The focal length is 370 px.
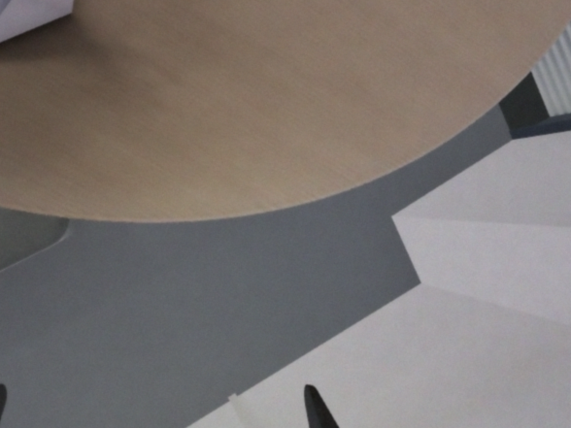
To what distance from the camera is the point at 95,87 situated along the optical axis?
202 mm

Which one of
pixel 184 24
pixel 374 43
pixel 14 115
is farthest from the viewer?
pixel 374 43

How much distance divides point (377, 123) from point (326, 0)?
9.3 cm

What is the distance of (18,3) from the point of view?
0.536 ft

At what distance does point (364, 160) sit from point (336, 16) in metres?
0.10

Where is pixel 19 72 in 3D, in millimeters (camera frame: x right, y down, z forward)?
(-157, -85, 183)

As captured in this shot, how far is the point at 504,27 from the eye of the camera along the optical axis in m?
0.33

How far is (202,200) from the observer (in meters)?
0.23

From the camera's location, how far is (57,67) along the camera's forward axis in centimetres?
19.2

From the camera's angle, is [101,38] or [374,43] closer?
[101,38]

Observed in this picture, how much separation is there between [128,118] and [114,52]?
4.2cm

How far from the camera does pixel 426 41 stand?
0.30m

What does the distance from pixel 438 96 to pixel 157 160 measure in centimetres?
21.1

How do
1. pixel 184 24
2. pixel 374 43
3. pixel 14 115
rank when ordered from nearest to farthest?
pixel 14 115
pixel 184 24
pixel 374 43

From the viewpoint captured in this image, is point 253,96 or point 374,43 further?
point 374,43

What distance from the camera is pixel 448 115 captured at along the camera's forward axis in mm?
308

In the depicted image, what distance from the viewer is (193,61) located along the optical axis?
0.744 feet

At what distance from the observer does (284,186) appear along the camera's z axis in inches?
10.09

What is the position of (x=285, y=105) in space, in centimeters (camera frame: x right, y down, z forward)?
(-0.5, -7.6, 25.4)

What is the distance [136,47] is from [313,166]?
14.0 cm

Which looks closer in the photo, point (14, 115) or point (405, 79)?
point (14, 115)

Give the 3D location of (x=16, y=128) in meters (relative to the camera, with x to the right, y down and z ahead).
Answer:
(-0.158, -0.052, 0.184)

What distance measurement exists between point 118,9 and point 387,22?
0.618 ft
